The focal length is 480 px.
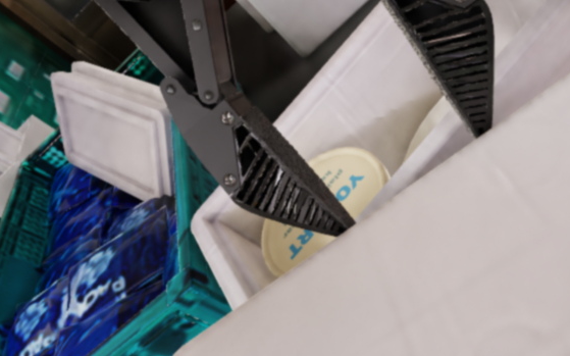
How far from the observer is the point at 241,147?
0.188 metres

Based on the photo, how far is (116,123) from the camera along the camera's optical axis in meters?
0.725

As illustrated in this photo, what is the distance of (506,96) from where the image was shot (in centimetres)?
26.1

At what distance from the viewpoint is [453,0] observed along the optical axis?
0.160 meters

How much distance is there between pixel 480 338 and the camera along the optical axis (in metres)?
0.134

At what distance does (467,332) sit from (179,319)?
293 millimetres

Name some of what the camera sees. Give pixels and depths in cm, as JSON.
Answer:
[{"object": "white foam lids", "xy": [121, 139], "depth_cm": 73.0}, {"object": "ice pack", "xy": [65, 180], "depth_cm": 86.9}]

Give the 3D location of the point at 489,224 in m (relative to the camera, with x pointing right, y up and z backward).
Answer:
(0.067, -0.015, -0.151)

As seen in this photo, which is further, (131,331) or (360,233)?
(131,331)

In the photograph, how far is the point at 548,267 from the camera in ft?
0.431

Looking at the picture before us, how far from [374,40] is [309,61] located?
42.9cm

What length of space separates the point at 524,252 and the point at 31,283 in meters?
0.772

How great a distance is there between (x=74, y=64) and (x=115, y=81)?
11.3 centimetres

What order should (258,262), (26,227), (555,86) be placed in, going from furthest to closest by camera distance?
1. (26,227)
2. (258,262)
3. (555,86)

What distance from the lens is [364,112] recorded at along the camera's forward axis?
396 mm

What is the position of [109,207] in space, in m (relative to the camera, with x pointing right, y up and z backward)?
(-0.273, -0.047, -0.783)

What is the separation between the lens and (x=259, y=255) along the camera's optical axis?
0.379 meters

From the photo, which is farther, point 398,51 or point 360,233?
point 398,51
